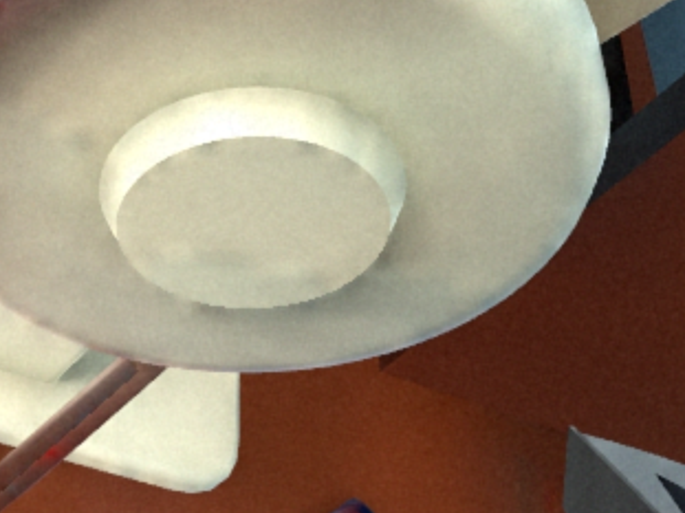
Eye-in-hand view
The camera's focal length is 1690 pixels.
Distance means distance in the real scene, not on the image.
Find the distance between the spot at pixel <186, 443> and the spot at pixel <613, 487>. Round it.
about 8 inches
From the spot at pixel <457, 249>, how far is the spot at pixel <542, 278>? Round it.
about 10 inches
Based on this photo, what's the distance between the spot at pixel <137, 404> and the spot at pixel <238, 337>? Round it.
about 5 inches
quick check: the spot at pixel <613, 487> or the spot at pixel <457, 249> closer to cam?
the spot at pixel <613, 487>
Is the spot at pixel <137, 404> more distant from the camera than 10 inches?
yes
Hey, which is nearer the camera, the spot at pixel <238, 337> or the spot at pixel <186, 443>?
the spot at pixel <238, 337>
How far is the spot at pixel <115, 71> from where the picture was taken? Round it.
about 9 inches
please estimate depth for the spot at pixel <542, 278>
Round it.
about 20 inches
